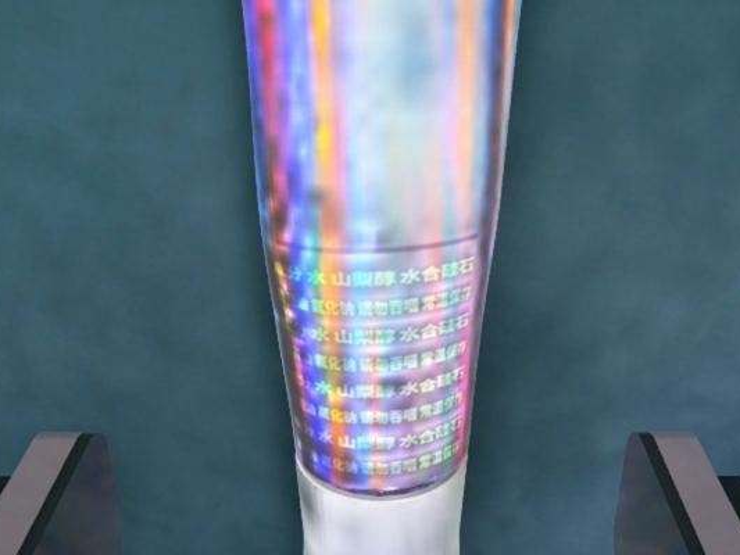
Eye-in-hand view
Range to the spot at (226,244) in centimetres?
17.4 centimeters

Depth check: is the spot at (444,466) in front of the spot at (75,401) from the camera's point of view?
yep

How much distance separates the camera from the spot at (208,385) in centimetres?
19.0 centimeters

I want to know how far the spot at (669,147) is from the camera. [centimetres]
16.2 centimeters

